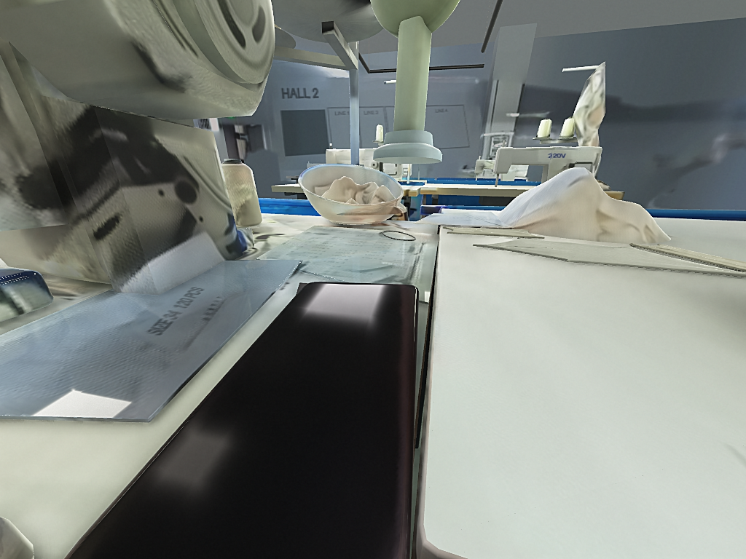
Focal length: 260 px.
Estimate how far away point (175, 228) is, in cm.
19.8
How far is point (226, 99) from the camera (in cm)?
17.3
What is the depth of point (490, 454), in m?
0.068
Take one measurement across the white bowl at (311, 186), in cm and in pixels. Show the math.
True size ≈ 15.9 cm
Edges: (303, 191), (401, 197)
Size in the image = √((401 - 303)² + (197 - 191)²) = 98 px
